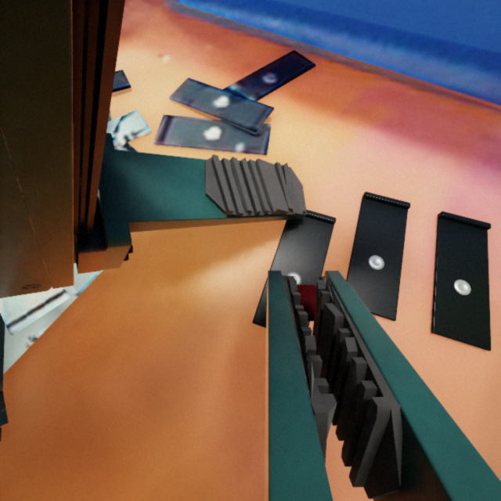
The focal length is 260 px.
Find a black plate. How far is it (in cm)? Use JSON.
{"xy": [371, 254], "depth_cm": 11.6}
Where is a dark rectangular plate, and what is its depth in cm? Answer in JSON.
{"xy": [264, 80], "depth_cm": 16.4}
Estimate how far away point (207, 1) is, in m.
0.19
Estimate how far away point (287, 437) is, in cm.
3.5
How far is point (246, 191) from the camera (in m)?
0.10
